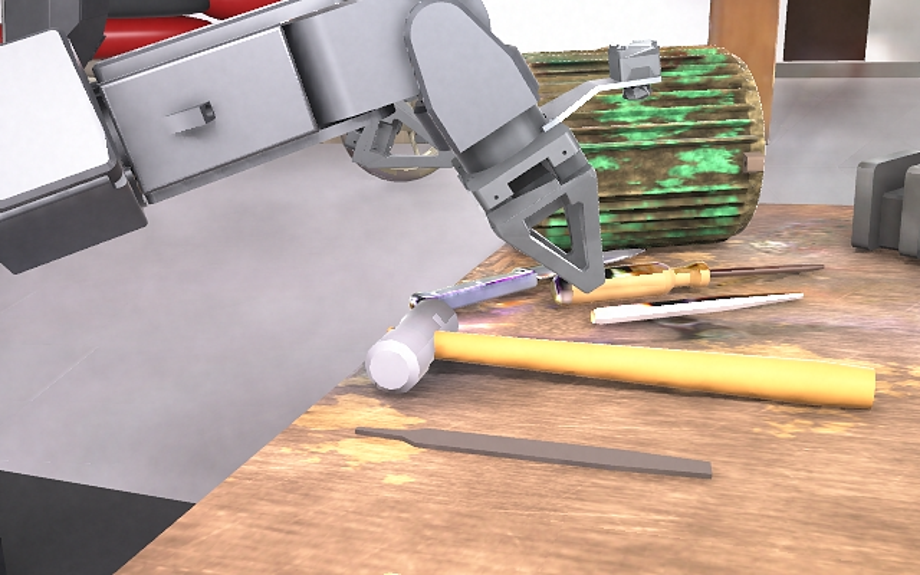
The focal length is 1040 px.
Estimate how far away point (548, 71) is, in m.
0.901
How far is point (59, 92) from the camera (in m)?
0.503
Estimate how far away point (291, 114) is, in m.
0.564
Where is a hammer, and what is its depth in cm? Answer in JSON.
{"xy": [815, 384], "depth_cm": 60.1}
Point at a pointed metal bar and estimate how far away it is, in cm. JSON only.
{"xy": [651, 314], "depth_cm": 76.8}
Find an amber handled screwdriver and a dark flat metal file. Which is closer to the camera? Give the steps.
Amber handled screwdriver: at (646, 276), depth ≈ 81.1 cm
Dark flat metal file: at (667, 463), depth ≈ 54.1 cm
Comparison: 54.1 < 81.1
Answer: dark flat metal file
